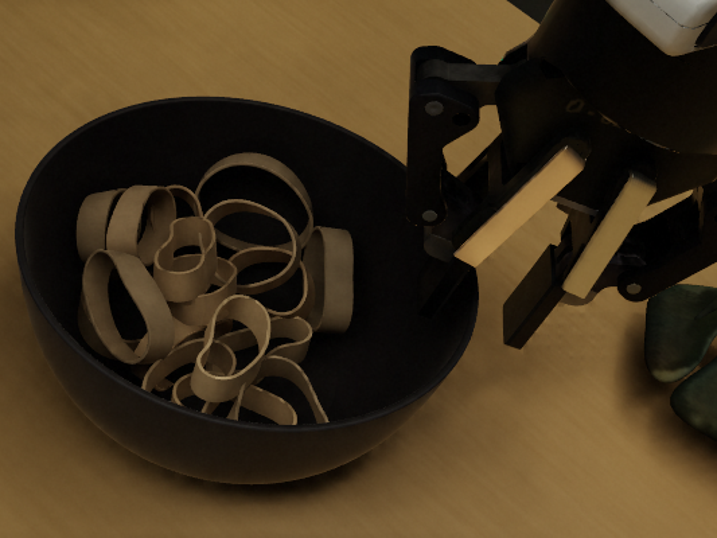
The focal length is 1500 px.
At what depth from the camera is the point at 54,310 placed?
0.574 m

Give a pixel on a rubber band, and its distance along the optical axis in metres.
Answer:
[237,310], 0.579 metres

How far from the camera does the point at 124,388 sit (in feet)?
1.614

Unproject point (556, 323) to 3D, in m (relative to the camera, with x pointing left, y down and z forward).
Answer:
(-0.088, 0.024, 0.664)

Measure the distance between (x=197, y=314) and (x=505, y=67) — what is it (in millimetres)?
157

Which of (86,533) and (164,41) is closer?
(86,533)

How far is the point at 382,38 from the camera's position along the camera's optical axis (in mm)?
786

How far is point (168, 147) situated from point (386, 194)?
9.1cm

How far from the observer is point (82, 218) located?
581 mm

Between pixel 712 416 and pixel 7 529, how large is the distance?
0.928 ft

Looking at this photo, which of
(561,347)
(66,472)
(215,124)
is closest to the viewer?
(66,472)

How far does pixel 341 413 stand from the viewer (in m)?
0.589

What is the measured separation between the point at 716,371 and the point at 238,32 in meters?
0.295

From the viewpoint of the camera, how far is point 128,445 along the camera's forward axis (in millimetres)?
528

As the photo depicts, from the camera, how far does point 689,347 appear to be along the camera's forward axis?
0.633 metres

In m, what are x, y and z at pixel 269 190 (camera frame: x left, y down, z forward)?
(0.037, -0.033, 0.632)

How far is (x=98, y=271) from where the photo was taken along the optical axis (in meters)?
0.576

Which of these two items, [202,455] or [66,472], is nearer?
[202,455]
